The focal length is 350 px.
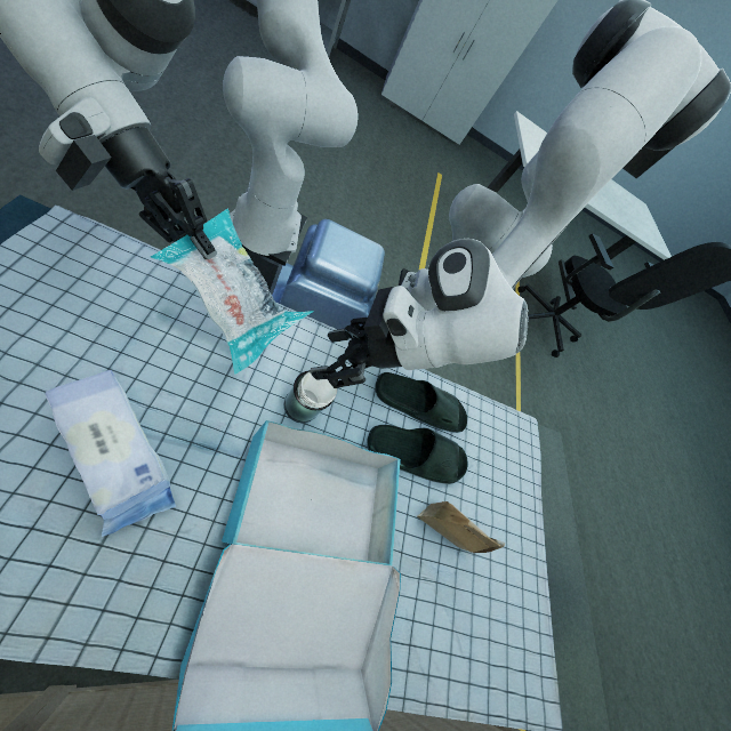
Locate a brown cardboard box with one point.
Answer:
(450, 525)

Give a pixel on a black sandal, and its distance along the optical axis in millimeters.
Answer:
(439, 458), 796 millimeters

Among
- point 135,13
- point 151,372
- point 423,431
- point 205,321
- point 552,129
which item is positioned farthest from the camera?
point 423,431

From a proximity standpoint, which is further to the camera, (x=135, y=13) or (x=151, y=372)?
(x=151, y=372)

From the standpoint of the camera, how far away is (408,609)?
2.225 ft

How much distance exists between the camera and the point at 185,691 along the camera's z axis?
474mm

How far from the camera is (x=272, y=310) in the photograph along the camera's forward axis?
608 millimetres

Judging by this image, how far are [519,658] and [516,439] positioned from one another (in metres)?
0.504

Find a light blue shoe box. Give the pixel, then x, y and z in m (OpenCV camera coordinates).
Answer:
(297, 600), at (-0.109, 0.375, 0.555)

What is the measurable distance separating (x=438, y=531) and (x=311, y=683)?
35.5 centimetres

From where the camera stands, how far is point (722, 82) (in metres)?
0.460

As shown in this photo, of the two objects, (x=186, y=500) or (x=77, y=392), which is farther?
(x=186, y=500)

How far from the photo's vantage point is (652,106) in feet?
1.339

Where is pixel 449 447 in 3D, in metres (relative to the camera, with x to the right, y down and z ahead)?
(0.198, 0.192, 0.817)

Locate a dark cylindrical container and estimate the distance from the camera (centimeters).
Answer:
(292, 411), 71.6 centimeters

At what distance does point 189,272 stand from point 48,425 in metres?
0.350

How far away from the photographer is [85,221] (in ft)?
2.436

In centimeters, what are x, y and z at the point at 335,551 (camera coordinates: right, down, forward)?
(-5.8, 35.5, 66.4)

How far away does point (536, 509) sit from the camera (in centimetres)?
92.6

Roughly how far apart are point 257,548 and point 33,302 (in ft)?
1.974

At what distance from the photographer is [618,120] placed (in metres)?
0.411
